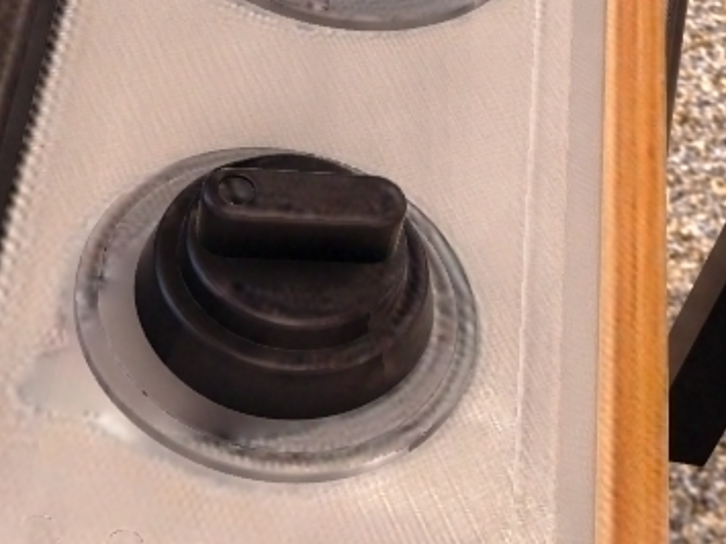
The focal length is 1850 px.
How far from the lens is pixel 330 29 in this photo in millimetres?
257

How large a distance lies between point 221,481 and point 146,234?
3.5cm

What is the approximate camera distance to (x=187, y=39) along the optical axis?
9.91 inches

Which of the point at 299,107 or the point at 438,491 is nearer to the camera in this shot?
the point at 438,491

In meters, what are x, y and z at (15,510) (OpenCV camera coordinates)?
(-0.039, 0.026, 0.204)

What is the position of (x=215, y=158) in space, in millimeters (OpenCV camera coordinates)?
(-19, -14, 237)

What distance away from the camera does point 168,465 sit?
21.1 centimetres

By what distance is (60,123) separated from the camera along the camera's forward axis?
0.239m

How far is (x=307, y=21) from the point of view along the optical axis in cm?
25.7

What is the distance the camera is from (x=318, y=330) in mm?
209

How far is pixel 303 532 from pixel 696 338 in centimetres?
61.9

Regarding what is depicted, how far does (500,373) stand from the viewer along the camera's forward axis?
0.743 ft

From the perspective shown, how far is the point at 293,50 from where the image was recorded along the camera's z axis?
9.99 inches

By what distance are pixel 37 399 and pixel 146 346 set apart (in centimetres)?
1.4

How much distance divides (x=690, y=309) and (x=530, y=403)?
617 millimetres

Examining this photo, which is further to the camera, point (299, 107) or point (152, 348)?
point (299, 107)

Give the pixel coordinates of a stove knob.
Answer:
[264, 238]
